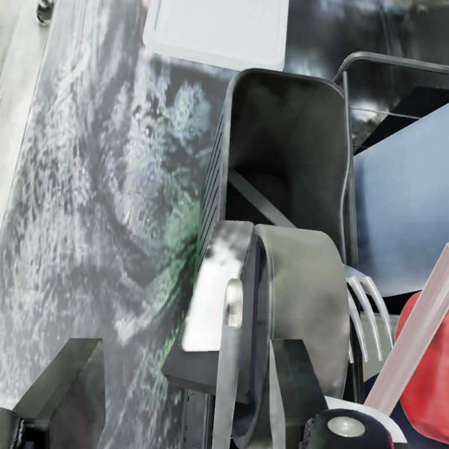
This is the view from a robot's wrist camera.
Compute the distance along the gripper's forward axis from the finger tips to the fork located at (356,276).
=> 9 cm
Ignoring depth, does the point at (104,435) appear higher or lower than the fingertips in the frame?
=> Lower
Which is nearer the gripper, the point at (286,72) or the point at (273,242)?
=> The point at (273,242)
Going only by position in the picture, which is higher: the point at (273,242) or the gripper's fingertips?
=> The point at (273,242)
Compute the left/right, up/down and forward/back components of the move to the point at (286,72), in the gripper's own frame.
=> Right by 4 cm, up by 9 cm and forward by 15 cm
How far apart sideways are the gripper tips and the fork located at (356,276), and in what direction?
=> Right by 6 cm
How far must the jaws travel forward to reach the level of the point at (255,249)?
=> 6 cm
